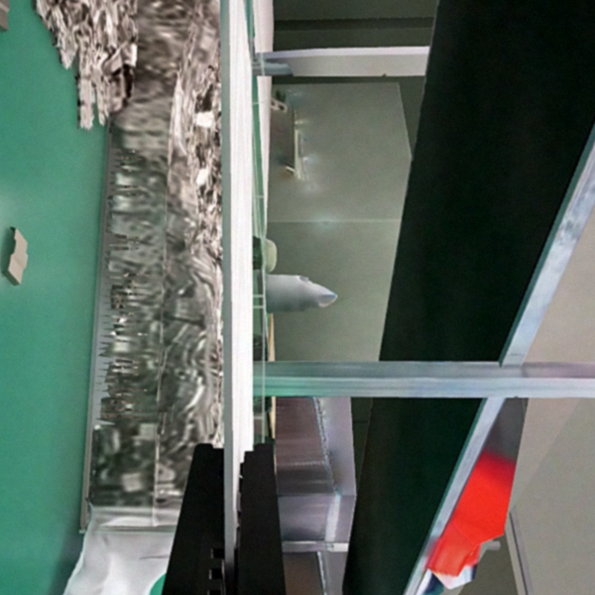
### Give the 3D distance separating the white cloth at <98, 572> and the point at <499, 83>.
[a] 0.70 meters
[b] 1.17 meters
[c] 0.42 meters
a

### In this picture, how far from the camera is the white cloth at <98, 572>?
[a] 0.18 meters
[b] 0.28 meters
b

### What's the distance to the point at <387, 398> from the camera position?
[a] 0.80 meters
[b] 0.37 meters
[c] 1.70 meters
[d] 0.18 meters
c

